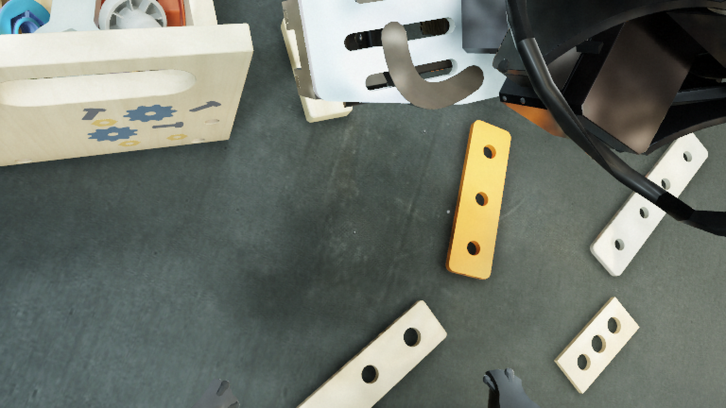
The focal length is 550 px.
<question>How far sideways must you move the gripper to be aligned with the yellow-orange board @ (486, 217)?</question>
<answer>3.4 in right, more or less.</answer>
<question>Distance the end effector must still advance to draw even with the long pale board @ (629, 222)?</question>
<answer>Approx. 9.7 in.</answer>
<question>tool tip to the short wooden board @ (570, 367), distance please</question>
<answer>Around 12.4 in to the short wooden board @ (570, 367).</answer>
<question>Gripper tips nearest to the wooden toolbox @ (133, 104) or pixel (445, 20)?</question>
<answer>the wooden toolbox @ (133, 104)</answer>
<question>How far forward must the end effector still travel before its fingertips draw even with the yellow-orange board @ (486, 217)?</question>
<answer>Roughly 8.7 in ahead of the tips.</answer>
